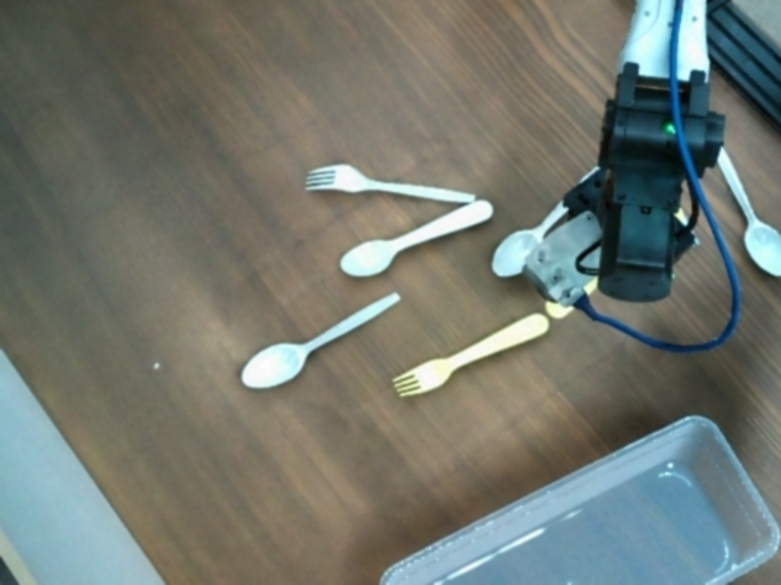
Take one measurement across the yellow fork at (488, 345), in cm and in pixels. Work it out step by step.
Real size ≈ 15.5 cm
Opposite edges: (398, 391), (544, 318)
Size in the image = √((544 - 398)² + (391 - 318)²) = 163 px
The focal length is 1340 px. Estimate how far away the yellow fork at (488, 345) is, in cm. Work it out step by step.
Distance from the camera = focal length · real size / size in the image = 1340 · 15.5 / 163 = 127.4 cm
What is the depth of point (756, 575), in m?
1.173
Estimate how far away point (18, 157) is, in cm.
132.3
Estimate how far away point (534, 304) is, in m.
1.271
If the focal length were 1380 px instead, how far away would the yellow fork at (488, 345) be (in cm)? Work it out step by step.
Distance from the camera = focal length · real size / size in the image = 1380 · 15.5 / 163 = 131.2 cm
